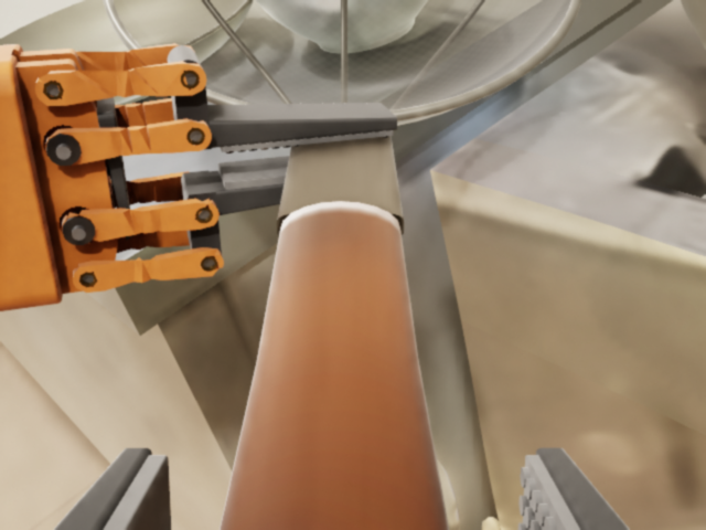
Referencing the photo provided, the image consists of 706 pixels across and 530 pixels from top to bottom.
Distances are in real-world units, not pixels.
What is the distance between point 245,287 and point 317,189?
278 mm

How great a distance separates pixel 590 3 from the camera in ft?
2.130

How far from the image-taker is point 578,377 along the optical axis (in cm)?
42.3

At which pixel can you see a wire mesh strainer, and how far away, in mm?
(327,346), 159 mm

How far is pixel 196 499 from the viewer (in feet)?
2.510

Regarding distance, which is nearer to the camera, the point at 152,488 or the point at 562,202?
the point at 152,488

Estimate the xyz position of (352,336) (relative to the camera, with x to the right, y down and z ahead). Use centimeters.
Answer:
(0.0, 1.5, 16.3)

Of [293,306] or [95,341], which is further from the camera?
[95,341]

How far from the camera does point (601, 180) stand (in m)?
0.373

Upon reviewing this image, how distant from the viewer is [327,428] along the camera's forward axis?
0.446 ft

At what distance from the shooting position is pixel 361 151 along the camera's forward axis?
0.273m

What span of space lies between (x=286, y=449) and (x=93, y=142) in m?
0.156

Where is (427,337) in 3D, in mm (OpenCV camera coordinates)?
(62, 60, 654)

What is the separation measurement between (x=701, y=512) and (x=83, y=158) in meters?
0.349

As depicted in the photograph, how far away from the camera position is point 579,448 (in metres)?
0.459

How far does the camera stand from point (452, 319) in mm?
669

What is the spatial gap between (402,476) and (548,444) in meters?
0.377
